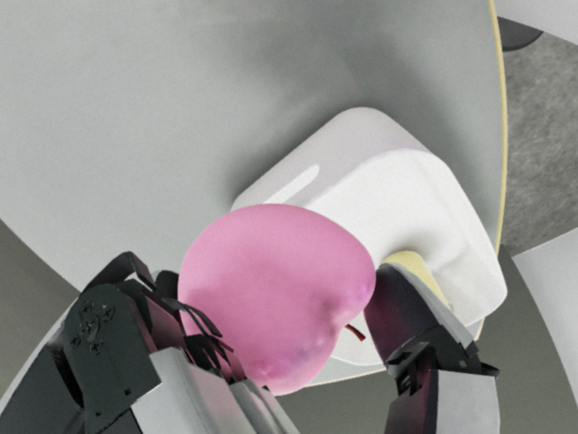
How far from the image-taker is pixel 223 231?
0.105 m

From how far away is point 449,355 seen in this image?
8.1cm

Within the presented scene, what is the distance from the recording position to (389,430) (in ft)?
0.281

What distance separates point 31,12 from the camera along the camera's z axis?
151mm

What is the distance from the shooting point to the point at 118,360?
1.32 inches

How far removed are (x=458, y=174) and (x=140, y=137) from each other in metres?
0.306

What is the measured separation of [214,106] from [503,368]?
62.84 inches

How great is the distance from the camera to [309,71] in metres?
0.213

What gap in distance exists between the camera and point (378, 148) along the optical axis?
164 millimetres

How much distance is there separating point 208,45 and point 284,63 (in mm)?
59

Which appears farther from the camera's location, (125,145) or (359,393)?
(359,393)

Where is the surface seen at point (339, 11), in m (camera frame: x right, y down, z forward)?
(0.036, -0.145, 0.182)

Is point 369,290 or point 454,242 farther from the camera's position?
point 454,242

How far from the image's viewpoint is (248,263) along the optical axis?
94 mm

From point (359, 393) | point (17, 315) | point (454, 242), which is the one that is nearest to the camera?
point (454, 242)

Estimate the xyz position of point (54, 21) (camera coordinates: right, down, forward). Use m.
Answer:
(-0.191, -0.159, 0.163)

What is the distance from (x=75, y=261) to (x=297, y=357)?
0.410m

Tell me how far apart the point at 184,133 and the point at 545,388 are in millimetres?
1670

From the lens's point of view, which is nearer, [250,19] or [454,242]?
[250,19]

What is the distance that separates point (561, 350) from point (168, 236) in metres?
1.851

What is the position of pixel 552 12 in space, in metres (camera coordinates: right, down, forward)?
(0.521, -0.396, 0.349)

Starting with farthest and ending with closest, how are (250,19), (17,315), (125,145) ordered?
(17,315) > (125,145) > (250,19)

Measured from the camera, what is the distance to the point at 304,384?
3.84 inches
